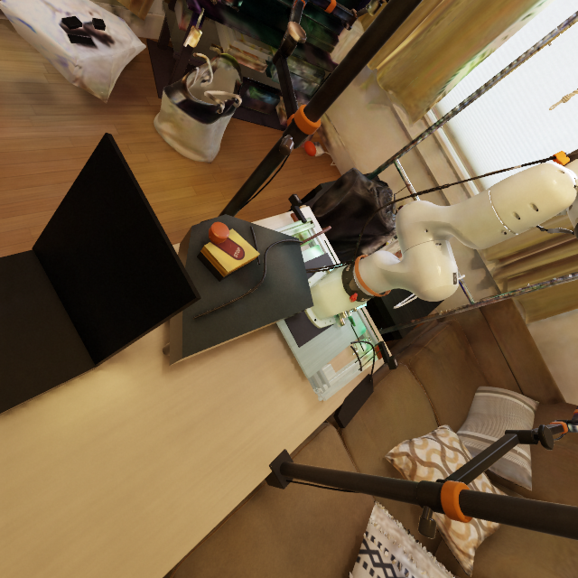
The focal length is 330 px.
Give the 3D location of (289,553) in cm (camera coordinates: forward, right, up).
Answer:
(102.9, 0.1, -82.4)

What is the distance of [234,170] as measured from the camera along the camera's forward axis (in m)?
2.022

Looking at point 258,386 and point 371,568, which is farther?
point 371,568

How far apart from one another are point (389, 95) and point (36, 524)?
2536 mm

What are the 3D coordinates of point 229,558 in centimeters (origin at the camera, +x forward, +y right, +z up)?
(94.2, -16.9, -77.0)

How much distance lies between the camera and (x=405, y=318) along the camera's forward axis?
1.754m

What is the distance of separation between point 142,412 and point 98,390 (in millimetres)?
97

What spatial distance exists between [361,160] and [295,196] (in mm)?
1647

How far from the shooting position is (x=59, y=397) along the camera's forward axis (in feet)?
2.052

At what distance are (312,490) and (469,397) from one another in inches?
46.44

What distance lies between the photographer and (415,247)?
30.38 inches

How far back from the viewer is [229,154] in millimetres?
2042

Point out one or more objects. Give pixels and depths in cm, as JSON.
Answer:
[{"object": "laundry basket", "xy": [190, 100], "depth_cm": 149.4}, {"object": "clothes rack", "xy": [526, 56], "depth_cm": 100.2}, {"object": "laptop computer", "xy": [105, 267], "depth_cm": 54.1}, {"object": "emergency stop box", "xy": [223, 240], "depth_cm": 67.8}]

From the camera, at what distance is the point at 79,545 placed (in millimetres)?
576

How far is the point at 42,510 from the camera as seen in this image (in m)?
0.564

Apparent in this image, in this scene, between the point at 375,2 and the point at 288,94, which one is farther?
the point at 375,2

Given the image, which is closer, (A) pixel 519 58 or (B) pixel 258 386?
(B) pixel 258 386

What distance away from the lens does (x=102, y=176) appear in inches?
19.13
